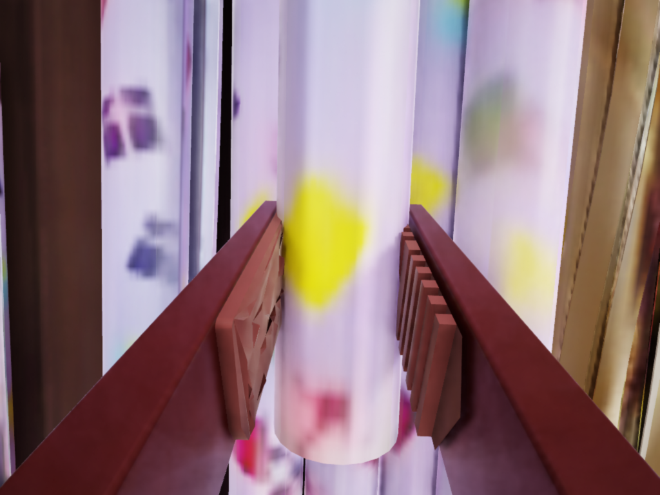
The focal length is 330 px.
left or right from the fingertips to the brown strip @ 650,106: Right.
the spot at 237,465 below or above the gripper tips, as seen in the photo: Below.
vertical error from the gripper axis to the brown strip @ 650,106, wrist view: Up: 3 centimeters.
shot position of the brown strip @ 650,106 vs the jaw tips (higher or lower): Higher.
